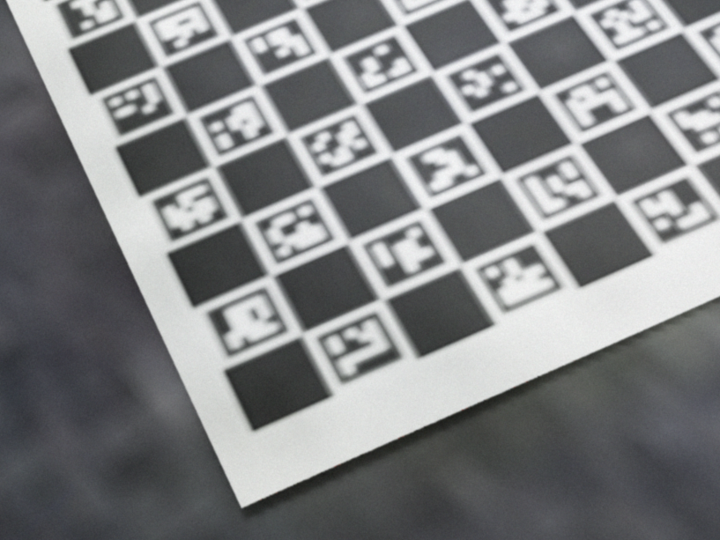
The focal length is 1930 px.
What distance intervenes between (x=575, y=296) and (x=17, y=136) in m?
0.155

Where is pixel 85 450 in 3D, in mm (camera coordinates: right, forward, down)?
(-61, 430, 40)

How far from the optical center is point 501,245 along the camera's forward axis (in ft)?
1.457

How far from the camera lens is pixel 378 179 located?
1.519ft

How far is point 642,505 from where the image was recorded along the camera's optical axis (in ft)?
1.309

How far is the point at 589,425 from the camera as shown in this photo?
41.3cm

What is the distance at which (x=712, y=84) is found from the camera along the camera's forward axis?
46.5 cm

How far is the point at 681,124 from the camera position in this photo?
1.505 feet

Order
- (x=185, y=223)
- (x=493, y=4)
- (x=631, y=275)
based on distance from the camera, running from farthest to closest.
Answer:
(x=493, y=4)
(x=185, y=223)
(x=631, y=275)

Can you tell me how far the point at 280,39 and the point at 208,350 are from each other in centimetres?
9.9

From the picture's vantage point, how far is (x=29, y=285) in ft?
1.519

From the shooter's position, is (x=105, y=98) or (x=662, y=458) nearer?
(x=662, y=458)

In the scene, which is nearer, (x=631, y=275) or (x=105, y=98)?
(x=631, y=275)

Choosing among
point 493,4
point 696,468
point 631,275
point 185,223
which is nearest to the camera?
point 696,468

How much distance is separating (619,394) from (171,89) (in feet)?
0.486

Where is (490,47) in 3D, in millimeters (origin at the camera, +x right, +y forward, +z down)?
(33, 485, -56)

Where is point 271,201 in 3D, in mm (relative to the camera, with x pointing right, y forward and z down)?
(-21, 464, -17)

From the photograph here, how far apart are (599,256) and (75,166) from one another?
136 mm

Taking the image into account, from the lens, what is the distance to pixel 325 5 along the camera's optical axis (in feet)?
1.652

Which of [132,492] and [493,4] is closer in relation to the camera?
[132,492]

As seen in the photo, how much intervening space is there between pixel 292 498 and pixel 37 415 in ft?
0.216

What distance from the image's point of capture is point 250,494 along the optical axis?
41.1 cm

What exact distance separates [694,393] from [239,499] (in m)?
0.100
